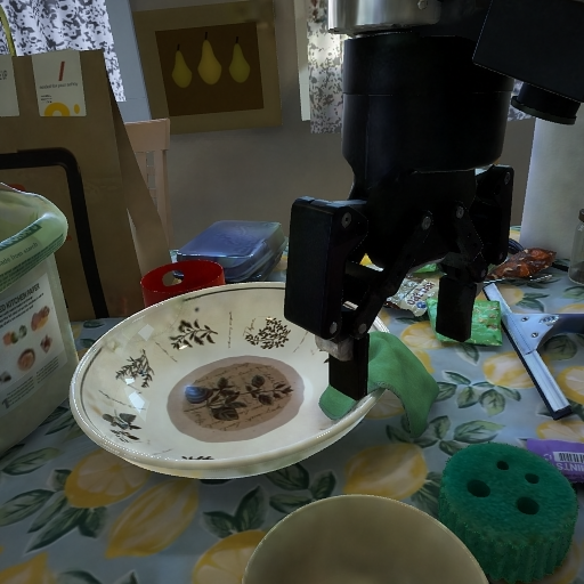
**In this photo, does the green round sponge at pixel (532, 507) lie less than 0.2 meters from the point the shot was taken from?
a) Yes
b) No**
b

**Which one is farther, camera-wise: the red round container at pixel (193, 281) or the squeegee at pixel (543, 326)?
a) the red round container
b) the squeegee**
a

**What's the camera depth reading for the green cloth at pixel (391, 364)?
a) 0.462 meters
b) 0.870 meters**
a

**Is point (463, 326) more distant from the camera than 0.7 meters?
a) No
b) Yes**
a

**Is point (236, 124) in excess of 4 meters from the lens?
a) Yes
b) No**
b

